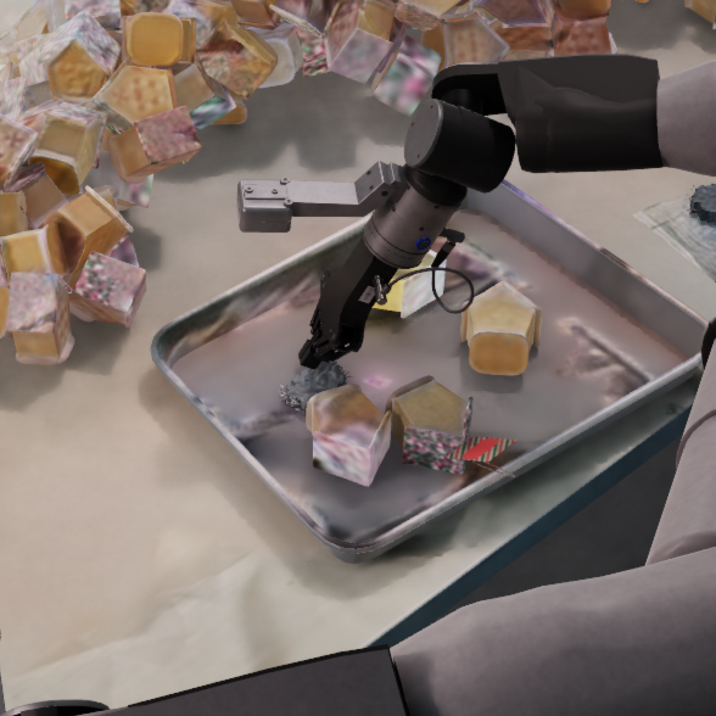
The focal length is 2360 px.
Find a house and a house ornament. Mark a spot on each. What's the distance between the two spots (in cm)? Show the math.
House: pixel (342, 424), depth ~ 200.2 cm
House ornament: pixel (445, 445), depth ~ 199.4 cm
Offset in the image plane ~ 8.8 cm
Depth offset = 200.2 - 199.4 = 0.8 cm
Distance = sqrt(offset in the image plane**2 + depth offset**2) = sqrt(8.8**2 + 0.8**2) = 8.8 cm
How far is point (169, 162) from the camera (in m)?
2.207
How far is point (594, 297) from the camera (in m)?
2.178
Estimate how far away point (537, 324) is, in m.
2.111
